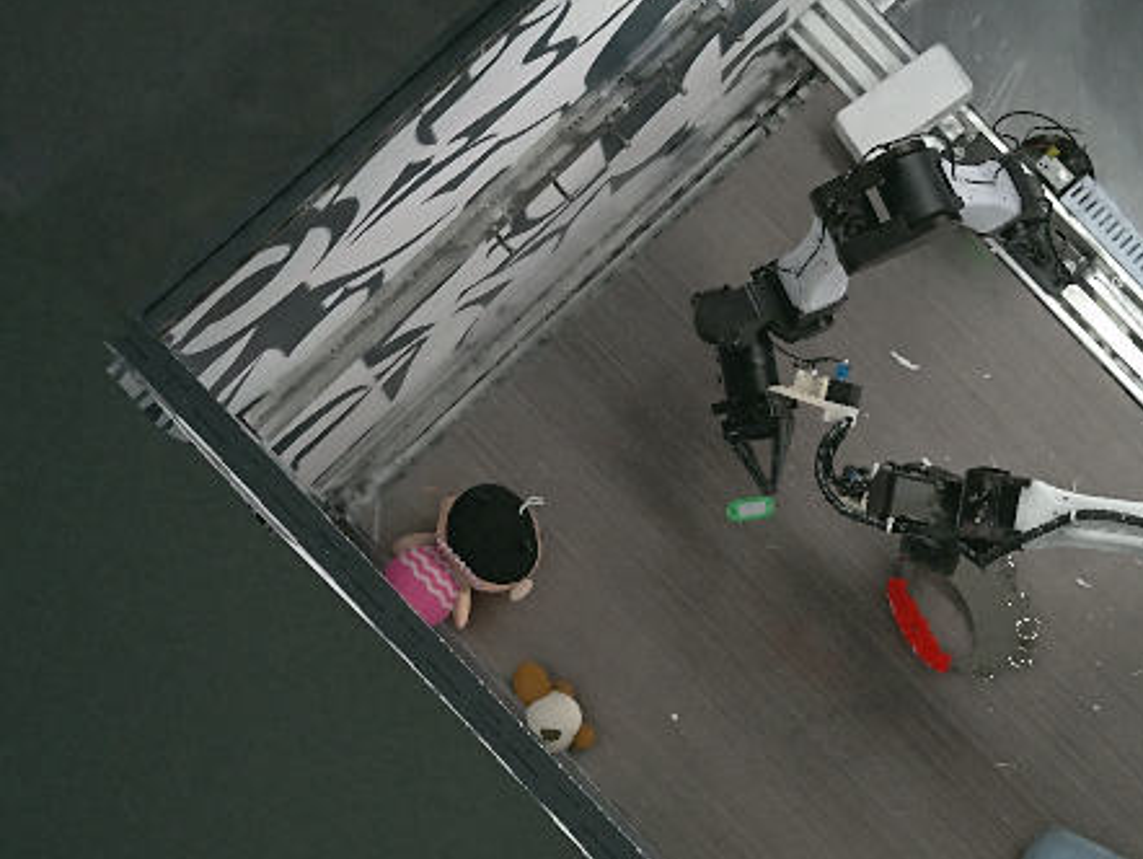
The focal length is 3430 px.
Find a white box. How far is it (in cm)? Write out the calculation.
Position in the image: (932, 78)
Edge pixels: (847, 147), (960, 67)
Size in pixels = √((960 - 847)² + (147 - 67)²) = 138 px
True size ≈ 14.9 cm
Depth = focal length × true size / size in pixels = 3430 × 14.9 / 138 = 370.3 cm
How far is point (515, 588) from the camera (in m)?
3.641
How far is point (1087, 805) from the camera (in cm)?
367.5
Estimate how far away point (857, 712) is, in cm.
368.3
